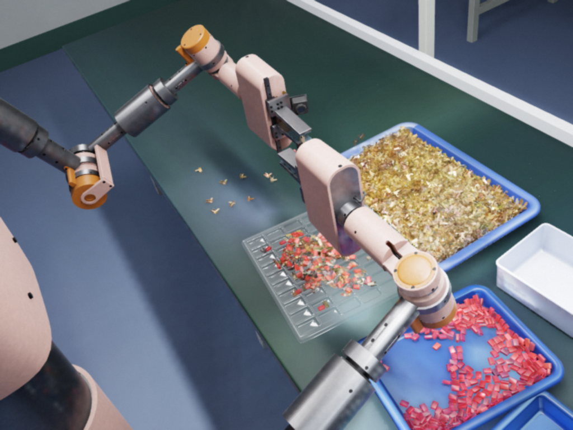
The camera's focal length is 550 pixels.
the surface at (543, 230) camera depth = 35.8 inches
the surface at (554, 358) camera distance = 29.9 inches
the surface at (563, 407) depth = 28.3 inches
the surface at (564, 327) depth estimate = 31.9 inches
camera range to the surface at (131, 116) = 40.3 inches
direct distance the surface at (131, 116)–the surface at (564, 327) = 32.0 inches
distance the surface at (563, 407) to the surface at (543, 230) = 11.9 inches
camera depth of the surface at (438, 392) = 30.5 inches
